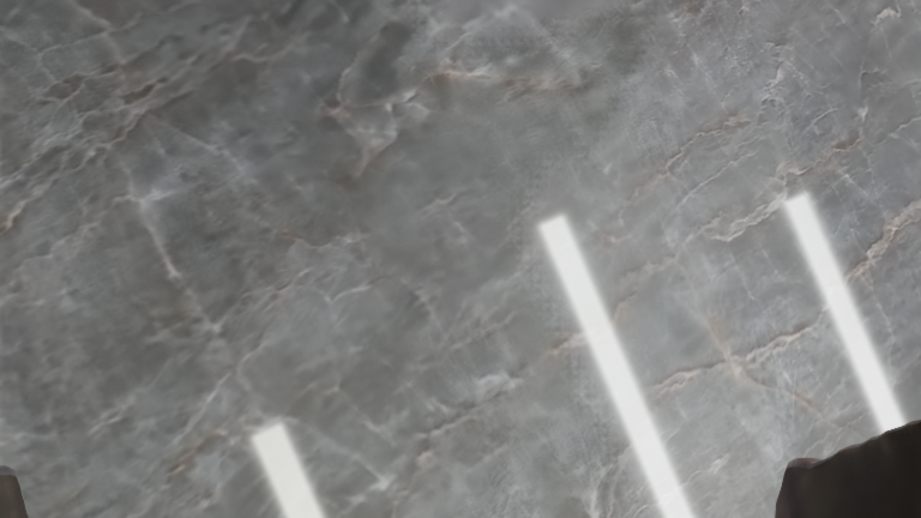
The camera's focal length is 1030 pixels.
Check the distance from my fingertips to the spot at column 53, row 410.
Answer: 176 millimetres.
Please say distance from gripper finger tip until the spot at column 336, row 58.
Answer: 211 millimetres.
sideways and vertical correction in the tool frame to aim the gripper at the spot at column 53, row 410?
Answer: 92 millimetres left / 71 millimetres down.
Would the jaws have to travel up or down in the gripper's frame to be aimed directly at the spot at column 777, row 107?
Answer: Down.
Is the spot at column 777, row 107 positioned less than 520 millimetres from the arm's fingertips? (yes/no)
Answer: Yes.
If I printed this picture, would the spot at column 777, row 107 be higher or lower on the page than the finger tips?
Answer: Higher.
